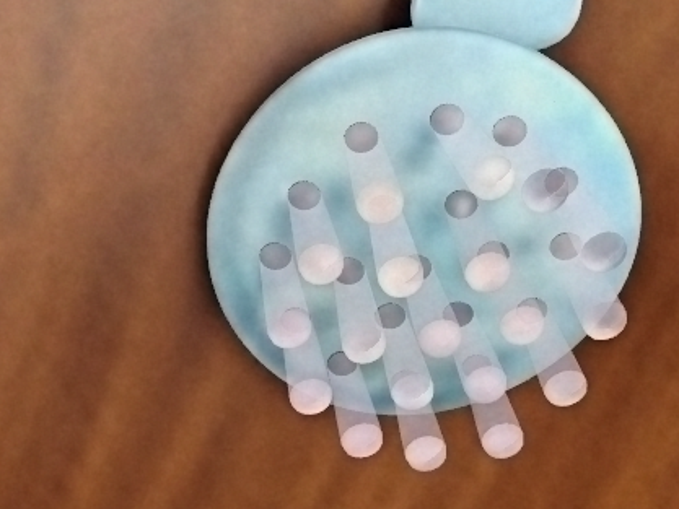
I'd like the distance from the camera to the surface at [389, 402].
A. 5.2 in B. 8.6 in
A
Tell me the distance from the camera to the surface at [240, 267].
A. 9.3 in B. 4.8 in
B
How much distance separates the camera from the light blue brush at [486, 165]?
A. 6.1 in B. 4.1 in
B
Which sits in front relative to the camera, the surface at [258, 155] or the surface at [601, 342]?
A. the surface at [601, 342] B. the surface at [258, 155]
B
From where this photo was taken, how far away is the surface at [157, 384]?
A. 1.7 in B. 1.0 in C. 5.4 in D. 3.1 in
C
Estimate the camera's range to the surface at [583, 57].
A. 7.4 in B. 5.1 in C. 3.5 in
B
Report the depth value at the surface at [25, 225].
A. 0.9 in B. 1.6 in C. 5.0 in D. 2.8 in
C
